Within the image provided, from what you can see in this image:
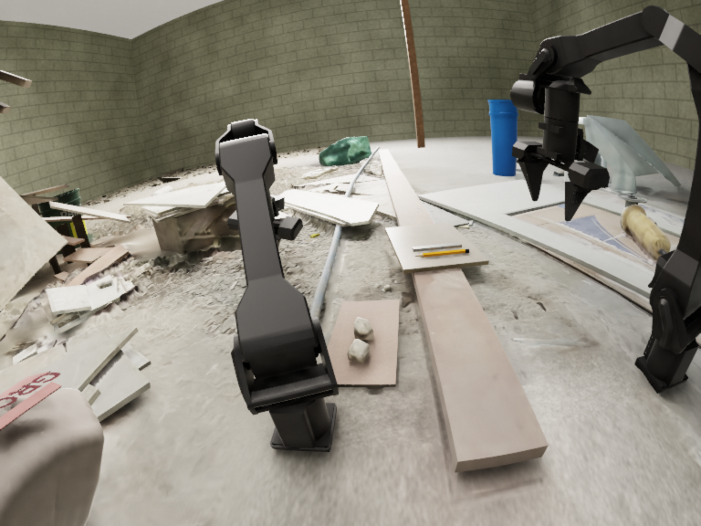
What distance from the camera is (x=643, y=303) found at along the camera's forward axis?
397 mm

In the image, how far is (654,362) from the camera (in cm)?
26.2

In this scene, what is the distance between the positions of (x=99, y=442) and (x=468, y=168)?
1891mm

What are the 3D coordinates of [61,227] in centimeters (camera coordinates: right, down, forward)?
(-126.1, -15.3, 101.6)

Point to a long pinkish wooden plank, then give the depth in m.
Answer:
(500, 405), 0.276 m

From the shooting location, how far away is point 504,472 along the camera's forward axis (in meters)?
0.235

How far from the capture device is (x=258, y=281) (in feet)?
1.011

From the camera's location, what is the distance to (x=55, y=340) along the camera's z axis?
0.507 m

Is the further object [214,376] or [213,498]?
[214,376]

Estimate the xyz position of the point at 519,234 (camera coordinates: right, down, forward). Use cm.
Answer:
(40.9, -7.0, 71.1)

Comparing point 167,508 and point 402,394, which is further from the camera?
point 402,394

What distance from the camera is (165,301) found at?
658 mm

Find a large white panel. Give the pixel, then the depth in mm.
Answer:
(628, 274), 470 mm

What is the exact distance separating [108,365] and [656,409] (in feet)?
2.567

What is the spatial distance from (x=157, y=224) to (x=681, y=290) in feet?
4.067

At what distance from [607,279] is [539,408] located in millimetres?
365

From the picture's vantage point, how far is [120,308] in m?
0.633

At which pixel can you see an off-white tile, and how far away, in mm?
(402, 248), 640 mm

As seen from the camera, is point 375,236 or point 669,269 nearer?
point 669,269

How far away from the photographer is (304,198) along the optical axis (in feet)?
4.119
